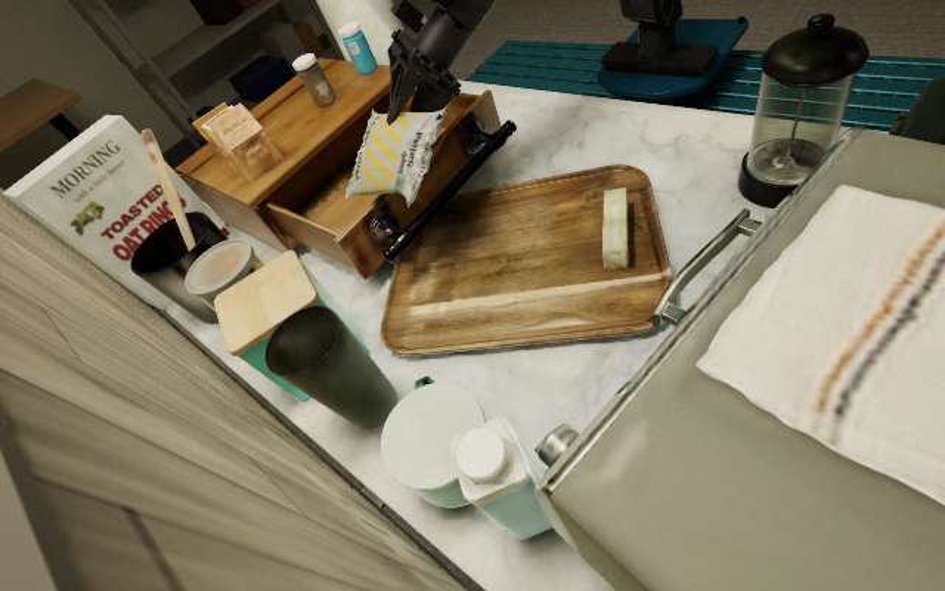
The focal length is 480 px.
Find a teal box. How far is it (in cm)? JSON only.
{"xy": [256, 316], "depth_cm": 59.1}
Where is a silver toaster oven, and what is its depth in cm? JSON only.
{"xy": [725, 511], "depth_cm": 26.2}
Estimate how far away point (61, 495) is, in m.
0.094
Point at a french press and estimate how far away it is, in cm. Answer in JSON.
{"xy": [821, 53], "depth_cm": 50.1}
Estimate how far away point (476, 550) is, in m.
0.490
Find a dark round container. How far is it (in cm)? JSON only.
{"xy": [312, 356], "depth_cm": 57.8}
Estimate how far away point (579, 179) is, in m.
0.771
